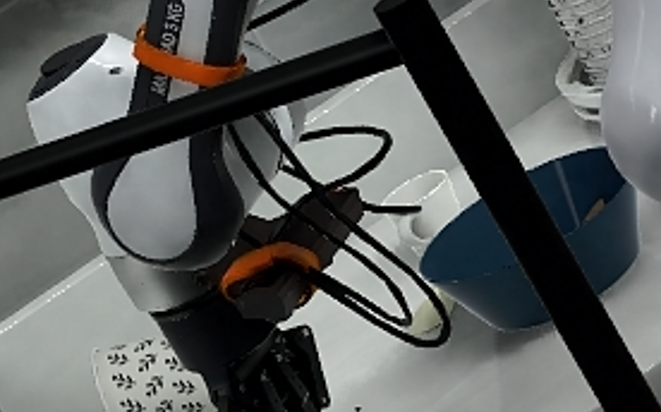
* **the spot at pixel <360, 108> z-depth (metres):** 4.20
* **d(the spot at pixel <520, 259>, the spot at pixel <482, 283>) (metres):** 0.96
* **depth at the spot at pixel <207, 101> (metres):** 2.88
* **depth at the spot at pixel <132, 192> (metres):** 3.42
